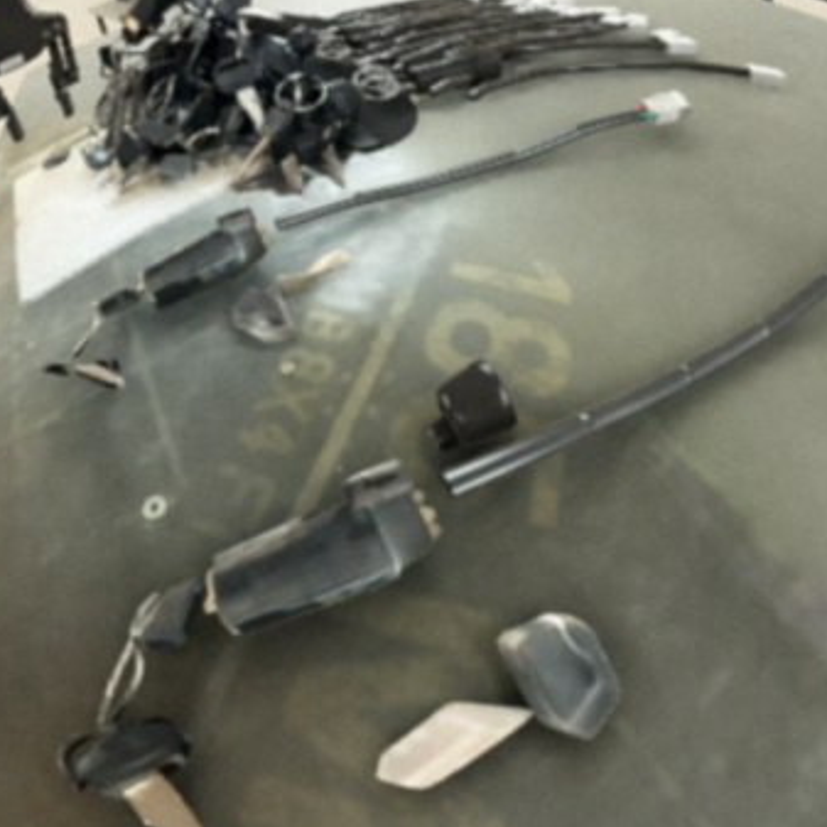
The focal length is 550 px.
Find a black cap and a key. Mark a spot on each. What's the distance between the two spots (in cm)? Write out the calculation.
Black cap: at (462, 408), depth ≈ 12.4 cm
Key: at (558, 646), depth ≈ 9.1 cm
Gap in the image plane ≈ 4.7 cm
Depth gap = 12.4 − 9.1 = 3.3 cm
Distance = √(gap in the image plane² + depth gap²) = √(4.7² + 3.3²) = 5.7 cm
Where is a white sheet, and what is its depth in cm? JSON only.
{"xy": [52, 200], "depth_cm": 31.8}
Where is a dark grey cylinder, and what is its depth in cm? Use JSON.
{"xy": [298, 550], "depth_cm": 10.5}
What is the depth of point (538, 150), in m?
0.228
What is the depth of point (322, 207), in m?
0.211
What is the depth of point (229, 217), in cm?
20.0
